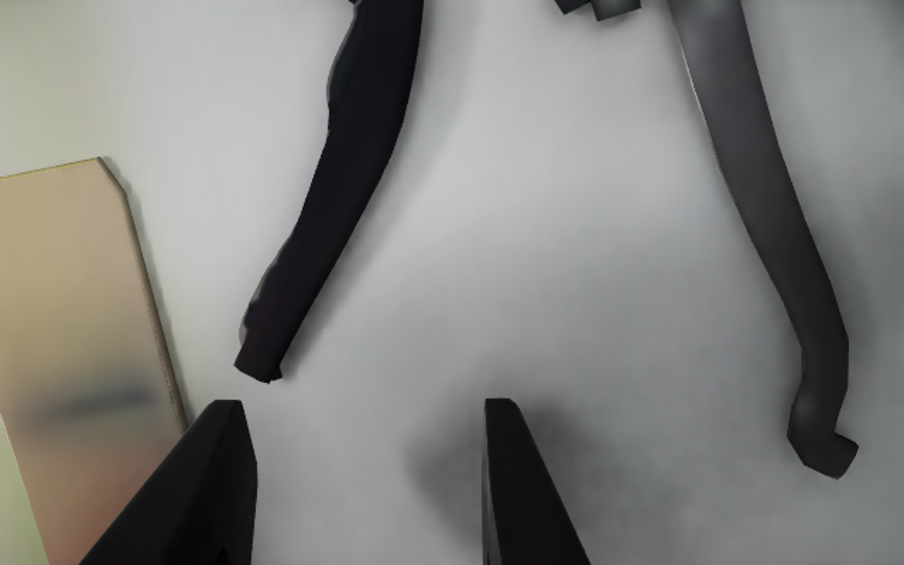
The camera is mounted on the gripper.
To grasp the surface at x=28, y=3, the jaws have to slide left.
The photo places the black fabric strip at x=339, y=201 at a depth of 0.109 meters.
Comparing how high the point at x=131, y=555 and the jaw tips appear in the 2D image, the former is lower.
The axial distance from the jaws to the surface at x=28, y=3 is 0.038 meters.
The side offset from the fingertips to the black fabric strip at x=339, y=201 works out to 0.004 meters to the left.
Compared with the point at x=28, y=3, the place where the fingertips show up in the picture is lower.
